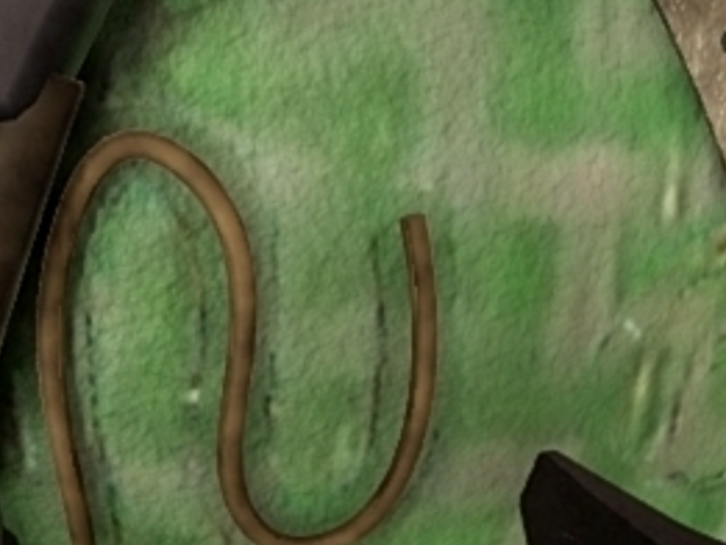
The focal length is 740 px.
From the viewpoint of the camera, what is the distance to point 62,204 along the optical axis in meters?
0.12

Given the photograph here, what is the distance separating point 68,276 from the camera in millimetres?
126

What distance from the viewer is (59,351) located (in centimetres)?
12.8

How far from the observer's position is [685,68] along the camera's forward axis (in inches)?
5.91

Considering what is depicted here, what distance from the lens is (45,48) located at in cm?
10.0

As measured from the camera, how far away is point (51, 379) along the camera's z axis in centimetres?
12.8

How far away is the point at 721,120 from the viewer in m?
0.15
